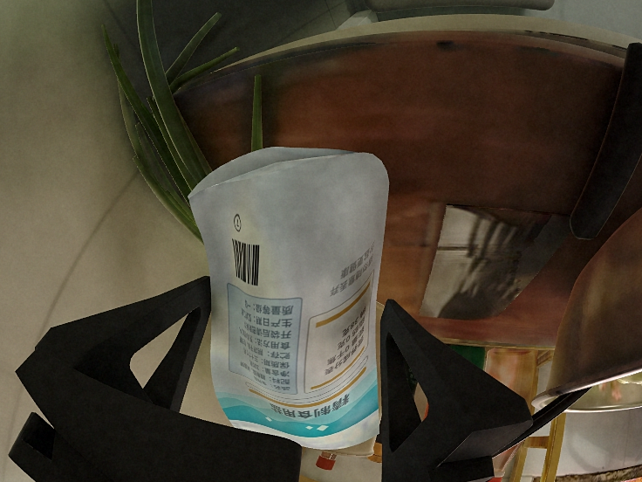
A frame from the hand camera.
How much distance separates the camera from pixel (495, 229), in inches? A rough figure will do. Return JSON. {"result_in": 6}
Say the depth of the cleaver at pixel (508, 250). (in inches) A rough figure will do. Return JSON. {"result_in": 6}
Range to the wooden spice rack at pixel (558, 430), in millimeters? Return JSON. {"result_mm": 208}
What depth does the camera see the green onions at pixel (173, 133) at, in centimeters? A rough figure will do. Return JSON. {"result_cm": 15}
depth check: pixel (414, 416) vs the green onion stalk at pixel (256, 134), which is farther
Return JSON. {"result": "green onion stalk at pixel (256, 134)"}
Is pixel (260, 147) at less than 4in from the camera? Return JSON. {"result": false}
